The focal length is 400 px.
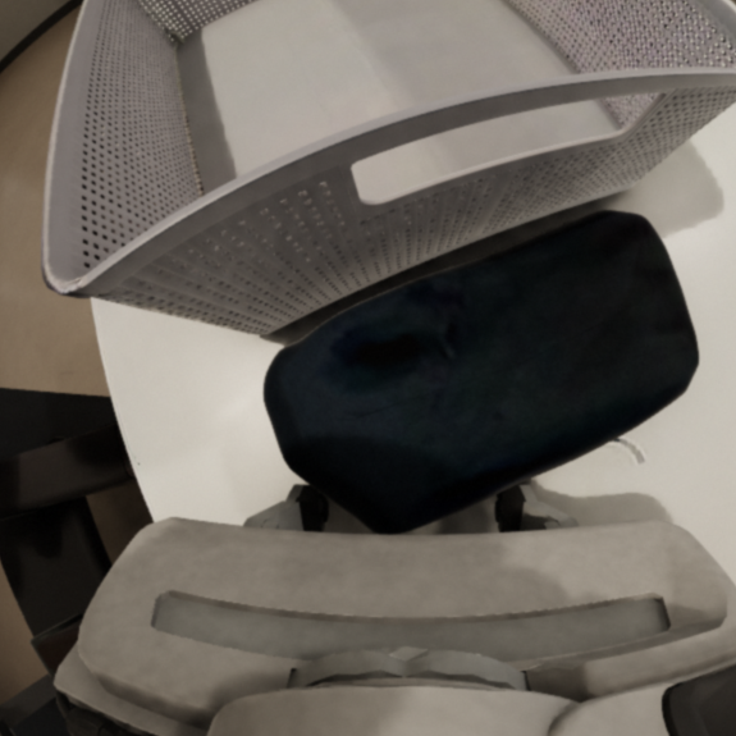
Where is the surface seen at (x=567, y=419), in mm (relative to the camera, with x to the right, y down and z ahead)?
(73, 18, 132)

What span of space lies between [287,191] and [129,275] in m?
0.047

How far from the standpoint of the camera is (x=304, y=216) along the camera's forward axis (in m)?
0.109

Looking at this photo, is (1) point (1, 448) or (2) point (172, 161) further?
(1) point (1, 448)

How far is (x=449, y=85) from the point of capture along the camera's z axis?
8.03 inches

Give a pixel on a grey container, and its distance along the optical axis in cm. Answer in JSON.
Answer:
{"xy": [435, 141], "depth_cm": 20.0}

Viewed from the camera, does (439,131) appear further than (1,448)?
No

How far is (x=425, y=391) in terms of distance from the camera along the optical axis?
135 millimetres

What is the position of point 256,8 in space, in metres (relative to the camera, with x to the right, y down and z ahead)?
(-0.109, -0.315, 0.242)

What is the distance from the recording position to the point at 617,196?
193 millimetres

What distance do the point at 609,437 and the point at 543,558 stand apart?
65 mm

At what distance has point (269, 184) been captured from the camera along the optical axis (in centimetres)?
8.4

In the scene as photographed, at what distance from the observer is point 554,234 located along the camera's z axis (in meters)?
0.151

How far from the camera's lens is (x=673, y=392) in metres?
0.135

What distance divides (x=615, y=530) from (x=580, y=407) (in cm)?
4.7

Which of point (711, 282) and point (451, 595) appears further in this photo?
point (711, 282)

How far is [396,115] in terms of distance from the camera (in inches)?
3.03

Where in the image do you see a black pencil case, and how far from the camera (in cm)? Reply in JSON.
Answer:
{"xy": [362, 405], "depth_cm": 13.4}

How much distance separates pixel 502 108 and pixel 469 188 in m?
0.049
